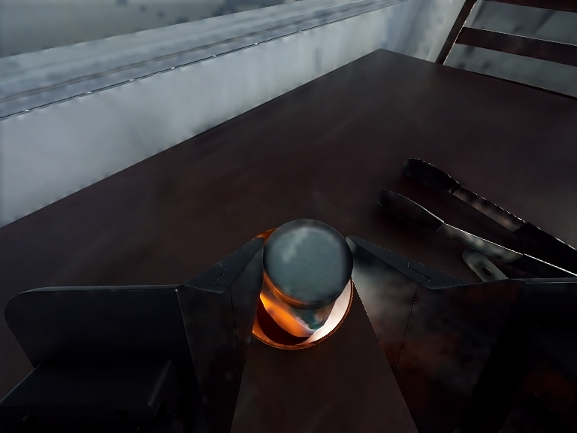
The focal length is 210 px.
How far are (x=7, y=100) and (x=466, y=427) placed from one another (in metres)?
0.382

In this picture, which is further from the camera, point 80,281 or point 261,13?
point 261,13

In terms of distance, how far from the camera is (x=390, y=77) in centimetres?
52.7

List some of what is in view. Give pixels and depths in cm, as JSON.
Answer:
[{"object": "chair", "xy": [470, 36], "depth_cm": 64.8}, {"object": "kitchen utensil", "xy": [485, 274], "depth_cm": 22.4}]

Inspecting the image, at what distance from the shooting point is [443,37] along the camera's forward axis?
3.181ft

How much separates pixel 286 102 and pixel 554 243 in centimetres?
44.6

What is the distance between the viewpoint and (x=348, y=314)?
0.659 ft

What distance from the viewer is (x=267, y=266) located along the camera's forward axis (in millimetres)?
94

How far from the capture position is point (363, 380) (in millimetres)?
172

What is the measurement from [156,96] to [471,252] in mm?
442

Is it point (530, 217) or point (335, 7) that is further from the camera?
point (335, 7)

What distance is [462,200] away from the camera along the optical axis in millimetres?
290

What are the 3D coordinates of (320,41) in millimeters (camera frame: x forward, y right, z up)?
(468, 70, 381)

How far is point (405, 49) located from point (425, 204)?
0.844 metres

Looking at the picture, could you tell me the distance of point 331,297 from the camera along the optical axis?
8.8 cm

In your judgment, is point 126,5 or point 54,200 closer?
point 126,5

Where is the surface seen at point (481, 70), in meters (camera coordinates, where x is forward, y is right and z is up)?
(0.947, 0.854, 0.645)

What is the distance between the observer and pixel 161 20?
26.4cm
